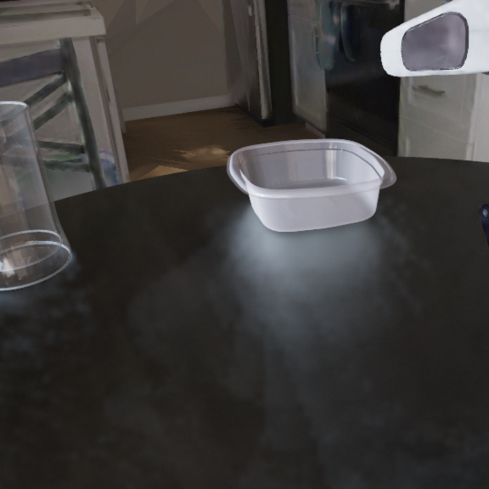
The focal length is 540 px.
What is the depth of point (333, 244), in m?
0.555
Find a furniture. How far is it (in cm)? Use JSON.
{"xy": [70, 74], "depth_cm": 121.8}
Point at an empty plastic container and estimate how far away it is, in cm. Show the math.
Location: (289, 200)
Edge pixels: (242, 191), (395, 174)
Apparent size = √((395 - 242)² + (191 - 174)²) = 154 px
Real size ≈ 16.3 cm
Distance from the camera = focal length · real size / apparent size = 540 · 16.3 / 154 = 57.2 cm
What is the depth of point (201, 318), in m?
0.454
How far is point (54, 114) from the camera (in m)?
1.253
